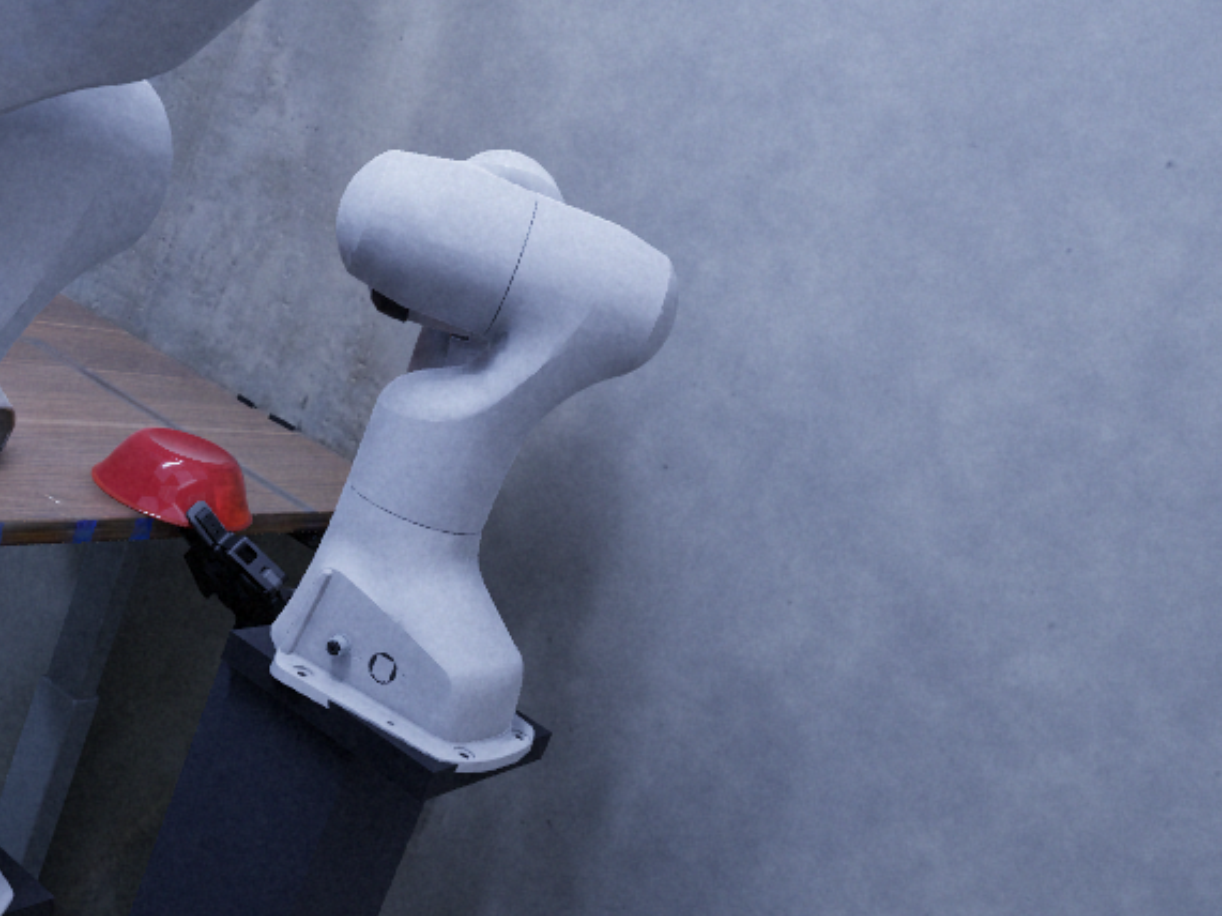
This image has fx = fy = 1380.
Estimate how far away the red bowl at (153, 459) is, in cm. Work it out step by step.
True span ≈ 13.7 cm
Edge pixels: (109, 454), (247, 501)
Span in pixels = √((247 - 109)² + (501 - 454)²) = 146 px
Depth = focal length × true span / span in pixels = 1380 × 13.7 / 146 = 129.5 cm
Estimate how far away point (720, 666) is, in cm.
144.5
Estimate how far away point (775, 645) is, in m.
1.41
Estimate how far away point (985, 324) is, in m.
1.30
